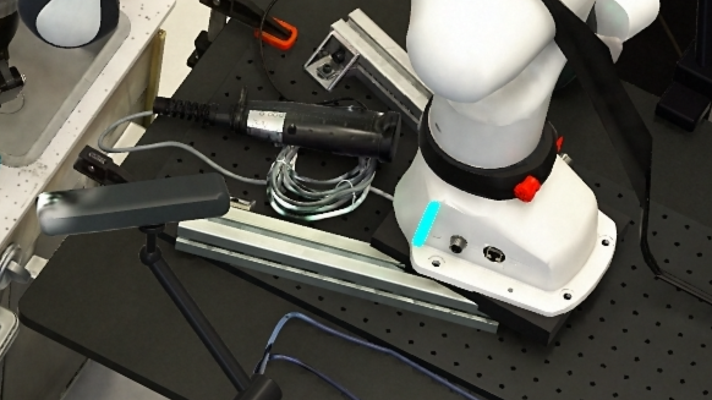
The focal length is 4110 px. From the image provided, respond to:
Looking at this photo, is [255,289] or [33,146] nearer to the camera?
[255,289]

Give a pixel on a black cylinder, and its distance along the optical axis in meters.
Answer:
(319, 127), 4.143 meters

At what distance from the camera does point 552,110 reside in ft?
14.002

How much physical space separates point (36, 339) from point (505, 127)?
0.934m

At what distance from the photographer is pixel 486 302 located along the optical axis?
4.034 m

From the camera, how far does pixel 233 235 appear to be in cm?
405.8

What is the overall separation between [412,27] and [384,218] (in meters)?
0.417

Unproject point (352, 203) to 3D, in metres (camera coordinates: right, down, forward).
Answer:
(-0.003, 0.004, 4.124)

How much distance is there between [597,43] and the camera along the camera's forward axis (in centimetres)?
378.8

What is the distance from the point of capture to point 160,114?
13.720 ft

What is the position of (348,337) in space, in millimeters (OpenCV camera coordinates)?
(-8, 135, 4055)

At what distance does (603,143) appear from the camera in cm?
425.0

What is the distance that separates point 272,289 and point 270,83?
0.842 ft

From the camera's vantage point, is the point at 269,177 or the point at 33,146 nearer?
the point at 269,177

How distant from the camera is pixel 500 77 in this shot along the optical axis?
12.337ft

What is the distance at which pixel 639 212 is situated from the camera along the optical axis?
4.186 meters

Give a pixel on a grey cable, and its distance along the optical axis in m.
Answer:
[291,206], 4.104 m

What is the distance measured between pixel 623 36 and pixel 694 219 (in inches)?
7.92
